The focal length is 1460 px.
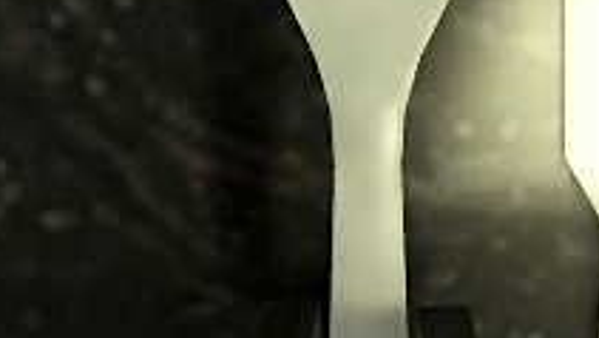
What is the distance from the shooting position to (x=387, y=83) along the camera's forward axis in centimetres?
17.3

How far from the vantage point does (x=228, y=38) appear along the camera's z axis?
192 mm

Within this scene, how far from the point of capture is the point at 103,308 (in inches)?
7.83

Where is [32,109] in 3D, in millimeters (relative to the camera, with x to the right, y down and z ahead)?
(-35, -8, 195)

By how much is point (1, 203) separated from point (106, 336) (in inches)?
0.89

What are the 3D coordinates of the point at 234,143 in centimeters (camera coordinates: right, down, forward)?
(-0.9, -0.3, 19.4)

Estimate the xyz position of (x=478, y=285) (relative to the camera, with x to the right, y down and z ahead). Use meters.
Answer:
(0.024, 0.016, 0.196)

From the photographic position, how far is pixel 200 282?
198 millimetres

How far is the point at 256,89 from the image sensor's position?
7.59 inches

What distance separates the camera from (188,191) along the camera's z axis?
0.20 m

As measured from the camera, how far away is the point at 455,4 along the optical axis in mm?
190

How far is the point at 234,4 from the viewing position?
19.1cm

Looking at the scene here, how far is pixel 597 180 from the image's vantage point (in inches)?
7.50
